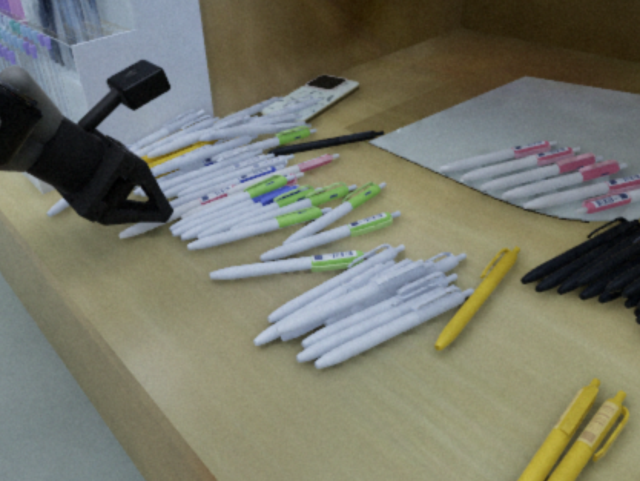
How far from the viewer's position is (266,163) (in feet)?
2.256

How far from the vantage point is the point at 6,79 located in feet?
1.395

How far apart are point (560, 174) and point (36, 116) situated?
504 millimetres

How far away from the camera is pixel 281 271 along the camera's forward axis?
1.750 feet

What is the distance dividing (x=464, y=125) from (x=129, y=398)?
0.695m

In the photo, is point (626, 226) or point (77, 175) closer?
point (77, 175)

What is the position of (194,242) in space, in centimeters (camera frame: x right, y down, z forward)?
(-11.7, 0.1, 56.7)

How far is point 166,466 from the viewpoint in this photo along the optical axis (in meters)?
1.014

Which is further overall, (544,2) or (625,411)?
(544,2)

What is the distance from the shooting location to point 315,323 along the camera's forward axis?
474mm

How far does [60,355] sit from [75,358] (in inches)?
7.84

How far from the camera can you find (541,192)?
62.1cm

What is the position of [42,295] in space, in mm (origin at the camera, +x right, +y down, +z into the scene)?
(-616, 122, 1341)

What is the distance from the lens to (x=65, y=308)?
1175 millimetres

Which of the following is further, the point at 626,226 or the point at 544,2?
the point at 544,2

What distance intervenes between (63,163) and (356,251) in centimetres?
25.7

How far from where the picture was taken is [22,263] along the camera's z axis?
1.387m

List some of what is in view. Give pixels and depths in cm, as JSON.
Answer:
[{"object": "white pen", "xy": [372, 291], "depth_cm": 48.5}, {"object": "black pen", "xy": [605, 266], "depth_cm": 50.0}]
